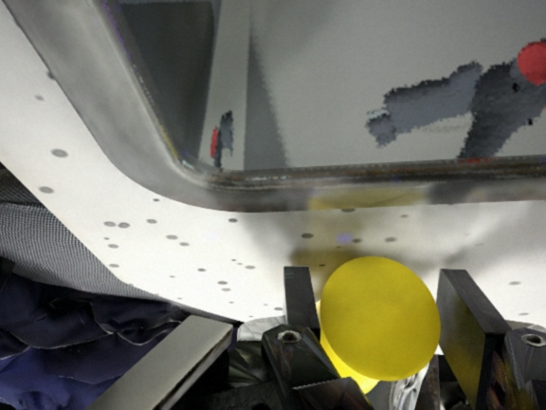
**Which is closer to the camera if you compare the spot at pixel x=411, y=12 and the navy cloth seen at x=98, y=317?**
The spot at pixel x=411, y=12.

**From the camera, how far is the spot at pixel x=474, y=25? I need it in millimeters.**
132 mm.

**the depth at the spot at pixel x=145, y=9? I need it in millimeters.**
94 mm.

**What's the camera depth reading for the spot at pixel x=327, y=327? I need it in millimeters.**
150 mm.

